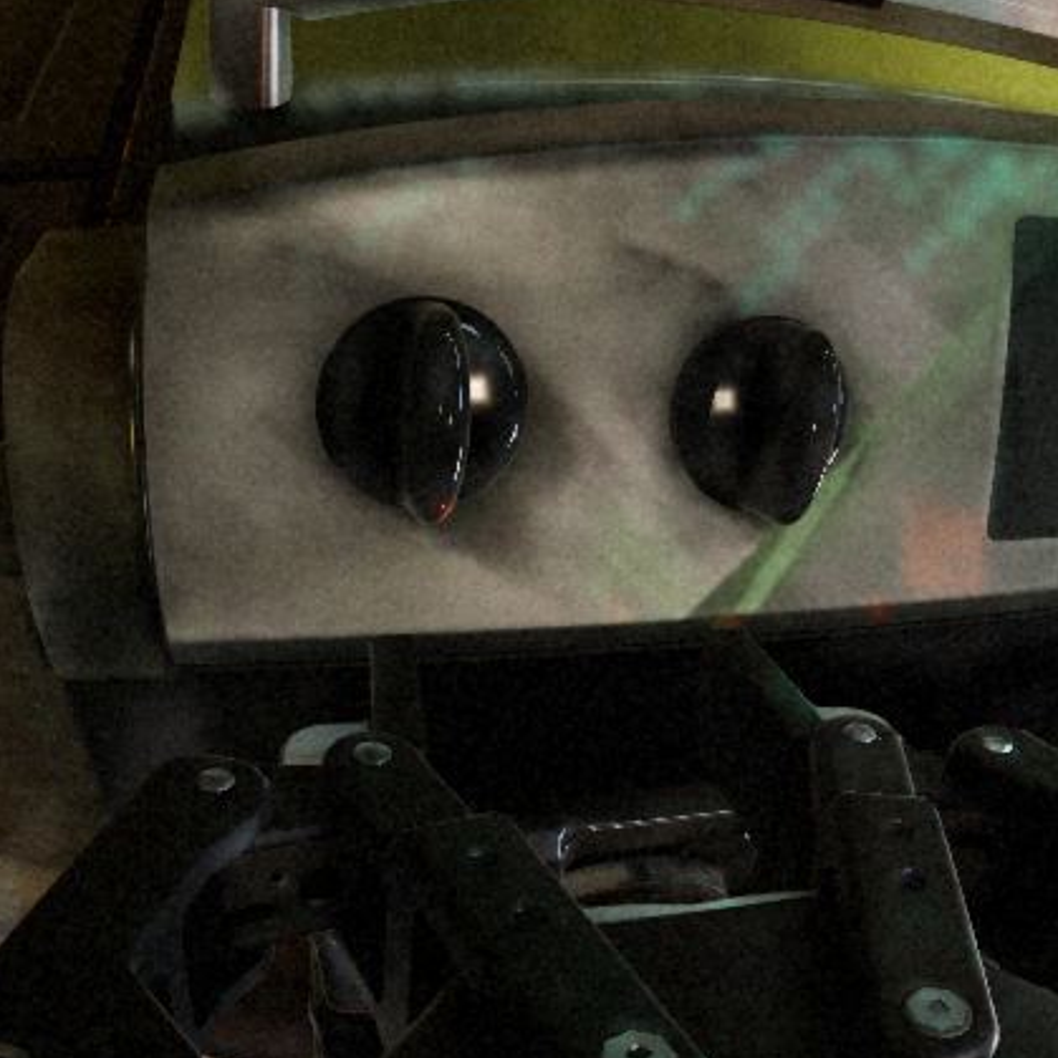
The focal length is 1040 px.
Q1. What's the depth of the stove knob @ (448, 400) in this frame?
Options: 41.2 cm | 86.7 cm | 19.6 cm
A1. 19.6 cm

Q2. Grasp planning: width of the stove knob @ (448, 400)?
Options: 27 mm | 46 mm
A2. 46 mm

